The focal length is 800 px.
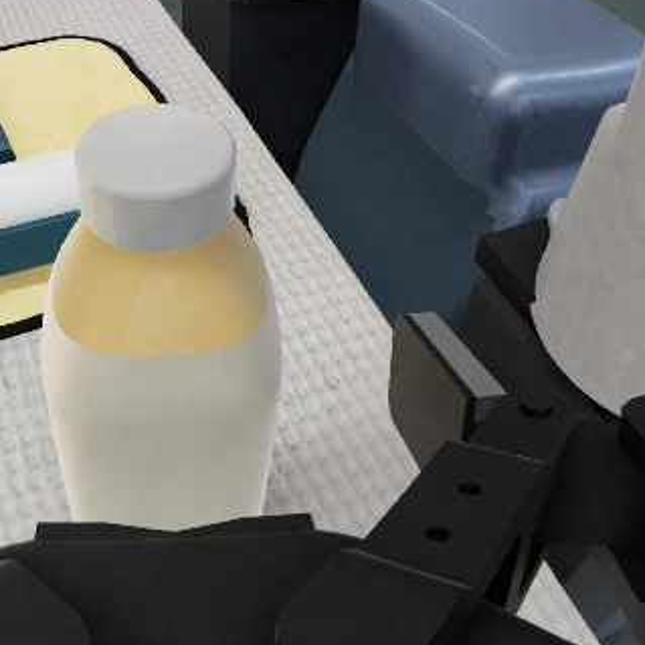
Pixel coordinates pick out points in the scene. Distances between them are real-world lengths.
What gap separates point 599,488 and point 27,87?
487 mm

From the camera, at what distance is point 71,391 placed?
0.18m

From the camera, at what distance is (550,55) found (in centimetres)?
53.5

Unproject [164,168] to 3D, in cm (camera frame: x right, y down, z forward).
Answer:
(-3.2, -3.1, 15.9)

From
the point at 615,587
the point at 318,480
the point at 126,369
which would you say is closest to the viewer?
the point at 615,587

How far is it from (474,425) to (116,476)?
0.12 m

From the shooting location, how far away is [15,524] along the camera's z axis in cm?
28.6

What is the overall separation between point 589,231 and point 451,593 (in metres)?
0.30

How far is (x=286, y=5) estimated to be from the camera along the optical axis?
0.65 meters

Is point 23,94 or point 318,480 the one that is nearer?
point 318,480

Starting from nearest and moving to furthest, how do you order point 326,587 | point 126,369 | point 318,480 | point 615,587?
point 326,587, point 615,587, point 126,369, point 318,480

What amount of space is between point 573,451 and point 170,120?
0.370 feet

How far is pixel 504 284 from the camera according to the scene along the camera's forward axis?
40.5 cm

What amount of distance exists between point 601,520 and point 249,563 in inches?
2.20

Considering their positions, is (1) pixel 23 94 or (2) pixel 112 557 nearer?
(2) pixel 112 557

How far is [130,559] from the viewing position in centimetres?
8.0

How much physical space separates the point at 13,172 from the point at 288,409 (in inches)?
6.52

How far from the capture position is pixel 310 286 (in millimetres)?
396

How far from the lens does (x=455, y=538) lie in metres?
0.08

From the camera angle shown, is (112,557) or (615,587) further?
(615,587)

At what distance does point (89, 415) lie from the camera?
0.601 ft

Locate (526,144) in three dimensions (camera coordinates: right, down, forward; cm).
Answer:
(14.5, -11.8, 53.7)

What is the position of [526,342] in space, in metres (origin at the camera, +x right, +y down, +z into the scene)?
(0.100, 0.012, 0.387)
